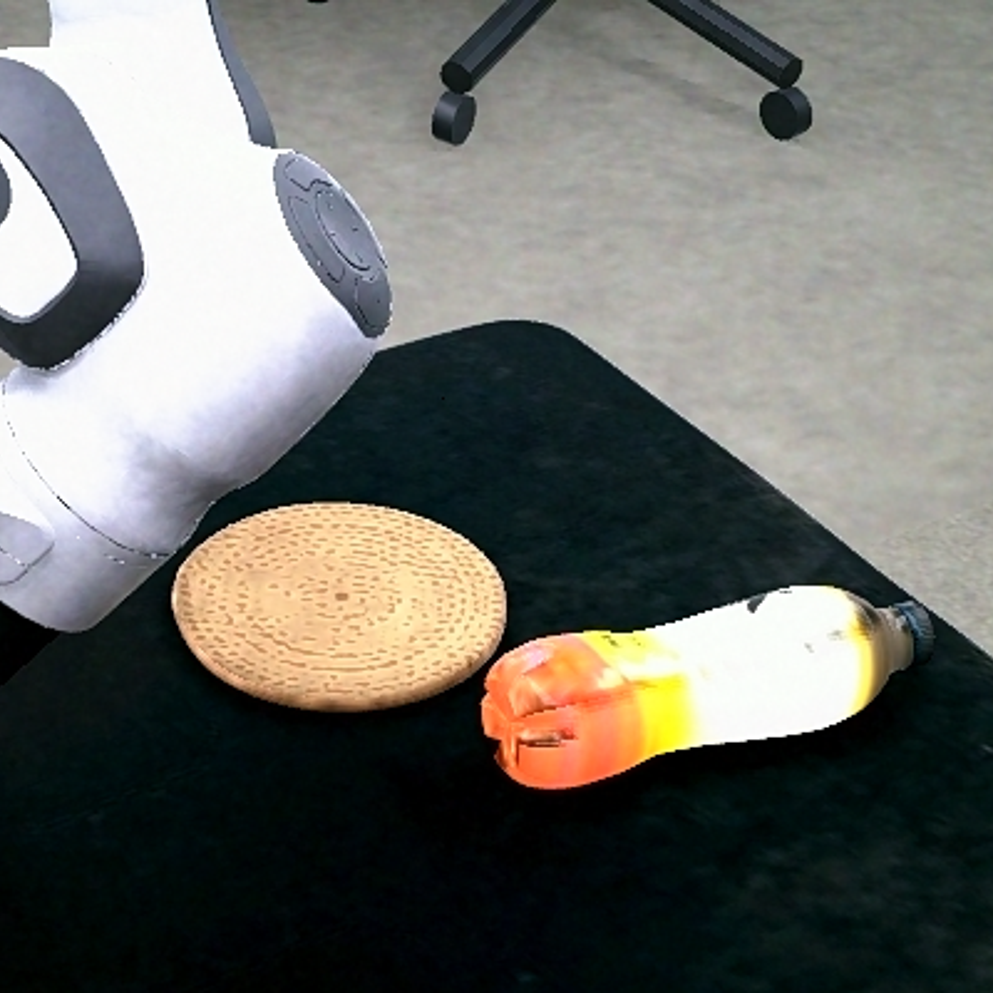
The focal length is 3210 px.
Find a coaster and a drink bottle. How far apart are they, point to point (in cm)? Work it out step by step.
Coaster: pixel (306, 626), depth: about 148.5 cm
Drink bottle: pixel (768, 676), depth: about 141.2 cm
Offset in the image plane: about 20.9 cm
Depth offset = 148.5 - 141.2 = 7.3 cm
Distance = sqrt(offset in the image plane^2 + depth offset^2) = sqrt(20.9^2 + 7.3^2) = 22.1 cm
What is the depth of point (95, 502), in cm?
112.0
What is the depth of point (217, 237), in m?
1.09
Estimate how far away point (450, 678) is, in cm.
146.4
